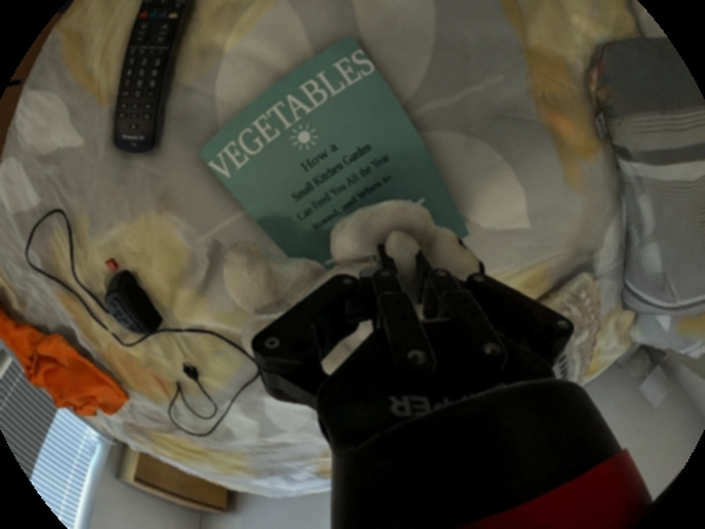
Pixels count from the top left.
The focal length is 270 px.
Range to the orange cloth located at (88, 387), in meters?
Maybe 0.326 m.

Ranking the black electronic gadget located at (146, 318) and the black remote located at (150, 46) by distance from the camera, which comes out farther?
The black electronic gadget is further away.

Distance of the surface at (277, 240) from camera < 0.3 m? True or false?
true

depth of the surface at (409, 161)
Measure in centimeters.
The depth is 21.5 cm.

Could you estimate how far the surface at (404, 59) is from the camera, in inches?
The depth is 7.7 in.

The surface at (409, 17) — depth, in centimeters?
Close to 17.6 cm.

